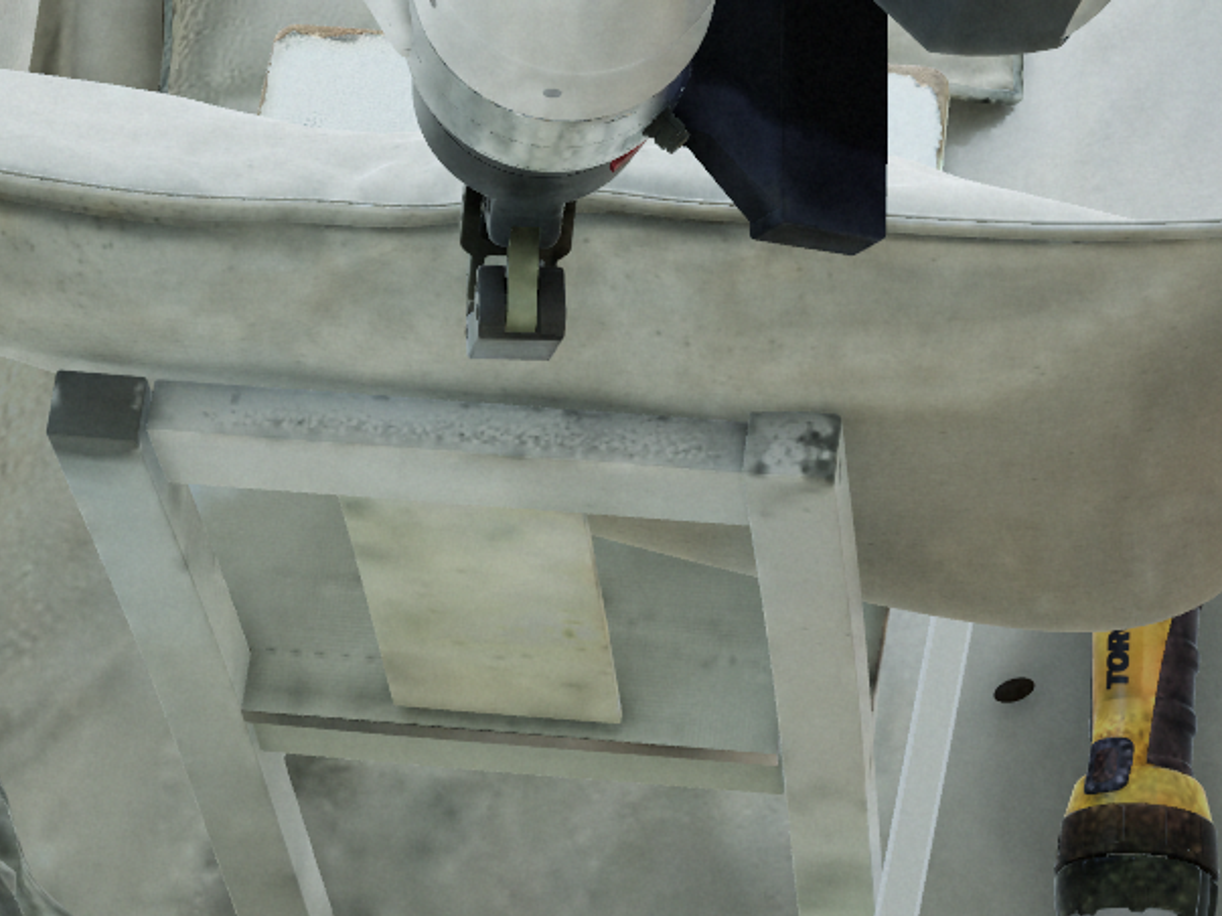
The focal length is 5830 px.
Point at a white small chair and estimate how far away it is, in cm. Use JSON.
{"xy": [355, 619], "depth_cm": 218.8}
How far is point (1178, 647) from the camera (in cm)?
236.6
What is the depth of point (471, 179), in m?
1.760
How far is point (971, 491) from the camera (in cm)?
200.4
